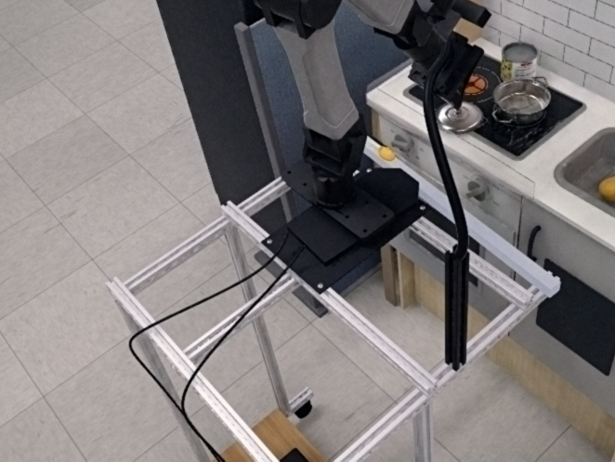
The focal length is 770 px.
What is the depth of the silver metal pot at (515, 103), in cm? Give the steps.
True size ≈ 9.6 cm
Edges: (495, 103), (550, 98)
Apparent size = √((550 − 495)² + (103 − 98)²) = 55 px
Distance from the camera = focal length × true size / apparent size = 770 × 9.6 / 55 = 134.4 cm
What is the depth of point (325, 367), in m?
1.860
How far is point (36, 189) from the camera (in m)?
2.437
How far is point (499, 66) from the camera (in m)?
1.484
